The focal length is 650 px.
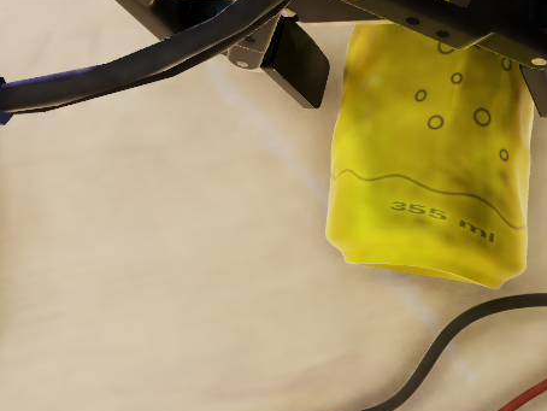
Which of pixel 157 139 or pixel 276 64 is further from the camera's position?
pixel 157 139

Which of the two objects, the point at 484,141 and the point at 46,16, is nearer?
the point at 484,141

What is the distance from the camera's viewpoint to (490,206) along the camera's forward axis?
0.195 m

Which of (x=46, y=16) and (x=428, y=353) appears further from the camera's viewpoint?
(x=46, y=16)

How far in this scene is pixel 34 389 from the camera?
0.288 m

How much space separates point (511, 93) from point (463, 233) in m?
0.051

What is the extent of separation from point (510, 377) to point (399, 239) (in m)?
0.089

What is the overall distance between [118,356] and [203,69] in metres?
0.127

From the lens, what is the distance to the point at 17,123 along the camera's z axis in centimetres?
30.6

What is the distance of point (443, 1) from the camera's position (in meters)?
0.153

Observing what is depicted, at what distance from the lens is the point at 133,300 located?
0.283 meters

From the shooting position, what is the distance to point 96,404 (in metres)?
0.281

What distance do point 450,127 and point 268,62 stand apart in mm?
69

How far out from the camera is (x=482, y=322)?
0.249 meters

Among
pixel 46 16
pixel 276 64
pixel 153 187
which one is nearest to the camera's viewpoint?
pixel 276 64

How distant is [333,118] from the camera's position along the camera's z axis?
0.894 feet

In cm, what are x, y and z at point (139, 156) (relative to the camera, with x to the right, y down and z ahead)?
(-5.9, -2.2, 29.1)

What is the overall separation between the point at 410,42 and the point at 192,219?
4.78 inches

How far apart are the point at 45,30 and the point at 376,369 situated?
0.215 metres

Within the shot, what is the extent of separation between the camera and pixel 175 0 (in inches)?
8.25

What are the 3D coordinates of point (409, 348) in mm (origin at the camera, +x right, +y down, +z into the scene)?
(53, 56, 254)

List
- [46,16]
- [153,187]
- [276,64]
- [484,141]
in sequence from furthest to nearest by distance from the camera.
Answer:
[46,16]
[153,187]
[276,64]
[484,141]

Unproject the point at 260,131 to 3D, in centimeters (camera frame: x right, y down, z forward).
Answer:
(-0.5, -3.2, 27.9)
